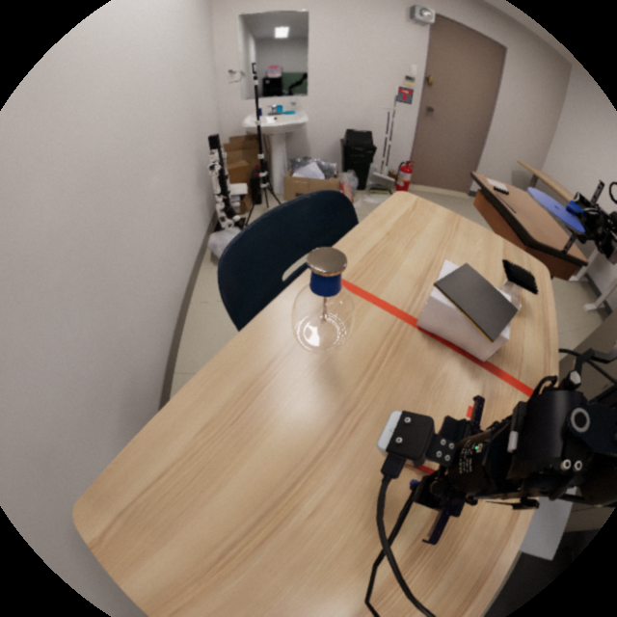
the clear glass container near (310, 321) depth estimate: 32.7 centimetres
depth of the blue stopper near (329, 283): 29.7 centimetres
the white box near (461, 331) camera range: 36.7 centimetres
